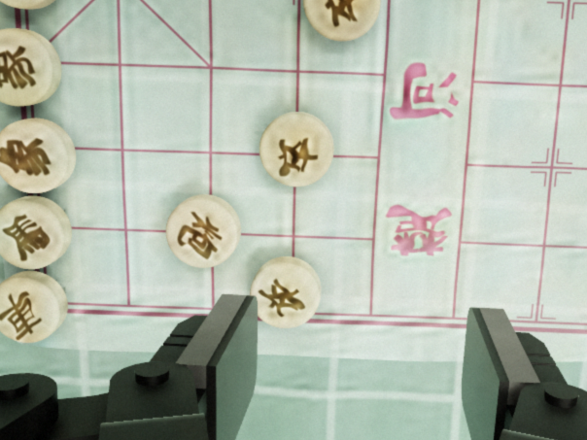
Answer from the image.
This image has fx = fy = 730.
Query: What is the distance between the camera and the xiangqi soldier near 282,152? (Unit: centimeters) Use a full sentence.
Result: Relative to the camera, the xiangqi soldier near 282,152 sits at a depth of 25 centimeters.
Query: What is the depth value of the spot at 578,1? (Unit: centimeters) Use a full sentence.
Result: The spot at 578,1 sits 24 centimeters from the camera.
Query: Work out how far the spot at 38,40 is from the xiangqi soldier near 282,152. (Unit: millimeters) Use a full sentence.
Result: Measured point to point, the spot at 38,40 and the xiangqi soldier near 282,152 are 87 millimeters apart.
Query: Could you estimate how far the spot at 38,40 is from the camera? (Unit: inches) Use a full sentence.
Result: The range from the camera to the spot at 38,40 is 10 inches.
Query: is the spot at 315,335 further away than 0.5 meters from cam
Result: No
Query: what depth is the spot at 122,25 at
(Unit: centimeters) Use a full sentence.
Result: The spot at 122,25 lies at roughly 26 centimeters from the camera.
